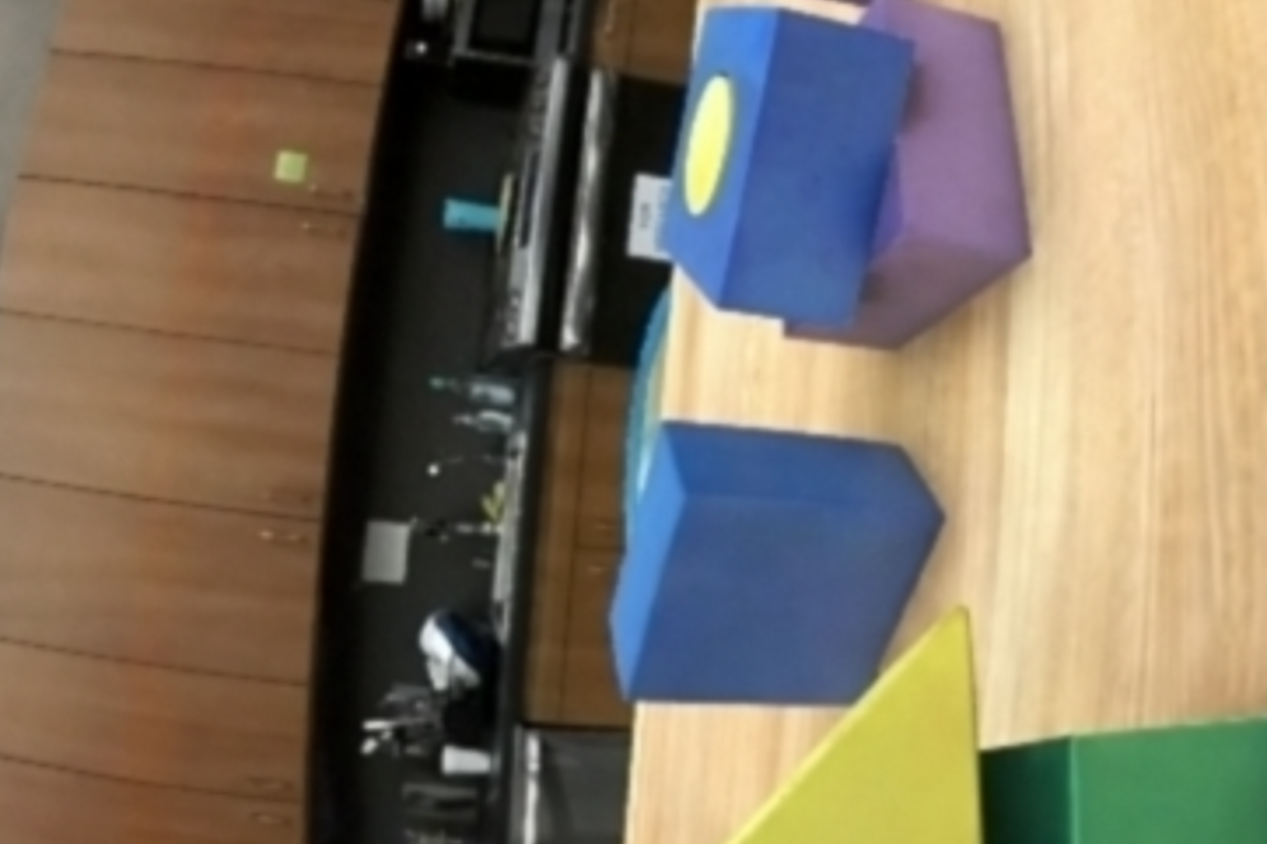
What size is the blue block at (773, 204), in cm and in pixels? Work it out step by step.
Actual span ≈ 7.4 cm
Edge pixels: (752, 314), (812, 14)
Apparent span = sqrt((812 - 752)^2 + (314 - 14)^2) = 306 px
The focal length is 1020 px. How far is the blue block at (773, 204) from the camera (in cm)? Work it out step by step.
Depth = focal length * actual span / apparent span = 1020 * 7.4 / 306 = 24.7 cm
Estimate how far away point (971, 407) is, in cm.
26.4
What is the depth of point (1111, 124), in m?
0.21
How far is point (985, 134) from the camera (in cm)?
24.9
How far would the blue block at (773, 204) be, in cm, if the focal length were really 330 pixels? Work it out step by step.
Depth = focal length * actual span / apparent span = 330 * 7.4 / 306 = 8.0 cm
